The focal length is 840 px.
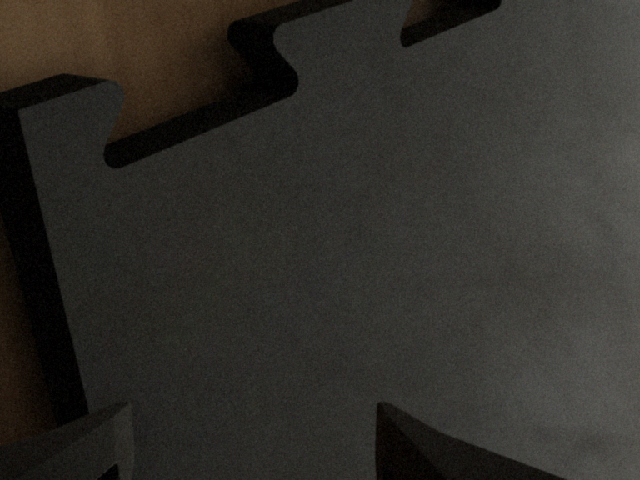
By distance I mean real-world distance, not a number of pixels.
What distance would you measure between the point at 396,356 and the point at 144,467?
11.9 centimetres

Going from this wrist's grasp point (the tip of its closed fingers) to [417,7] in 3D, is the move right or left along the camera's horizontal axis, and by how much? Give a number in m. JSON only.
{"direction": "right", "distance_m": 0.052}

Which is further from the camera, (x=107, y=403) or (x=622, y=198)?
(x=622, y=198)

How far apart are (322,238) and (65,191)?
9.6 centimetres

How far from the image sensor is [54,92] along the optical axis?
6.97 inches

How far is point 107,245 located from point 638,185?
14.99 inches

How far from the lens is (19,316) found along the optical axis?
21.7 centimetres

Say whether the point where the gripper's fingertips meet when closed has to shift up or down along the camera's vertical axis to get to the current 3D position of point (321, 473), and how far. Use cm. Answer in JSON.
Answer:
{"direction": "down", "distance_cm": 4.0}

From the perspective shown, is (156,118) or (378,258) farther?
(378,258)

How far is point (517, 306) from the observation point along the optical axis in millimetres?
389

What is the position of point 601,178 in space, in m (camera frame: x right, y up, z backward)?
(0.146, 0.032, -0.439)

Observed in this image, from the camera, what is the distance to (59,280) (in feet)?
0.600

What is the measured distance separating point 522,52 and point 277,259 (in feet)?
0.510

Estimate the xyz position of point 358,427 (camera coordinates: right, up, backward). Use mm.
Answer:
(14, -67, -299)

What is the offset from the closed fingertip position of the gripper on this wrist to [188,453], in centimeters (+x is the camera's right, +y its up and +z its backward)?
(-2.2, -1.9, -5.2)

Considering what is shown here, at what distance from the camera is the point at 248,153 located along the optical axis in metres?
0.223

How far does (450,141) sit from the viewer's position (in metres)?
0.306

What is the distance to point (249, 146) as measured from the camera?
0.222 metres

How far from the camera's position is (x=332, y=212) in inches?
10.17

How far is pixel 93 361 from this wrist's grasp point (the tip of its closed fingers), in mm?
45

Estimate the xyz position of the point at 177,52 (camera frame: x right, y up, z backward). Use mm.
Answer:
(-41, 54, -240)

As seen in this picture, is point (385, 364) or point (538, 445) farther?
point (538, 445)

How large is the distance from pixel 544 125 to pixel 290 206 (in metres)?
0.171

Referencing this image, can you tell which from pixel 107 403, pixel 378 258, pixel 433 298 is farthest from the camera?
pixel 433 298

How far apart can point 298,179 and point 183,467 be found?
0.284ft

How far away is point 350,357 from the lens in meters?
0.284

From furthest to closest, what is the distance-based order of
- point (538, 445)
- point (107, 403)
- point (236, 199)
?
point (538, 445), point (236, 199), point (107, 403)
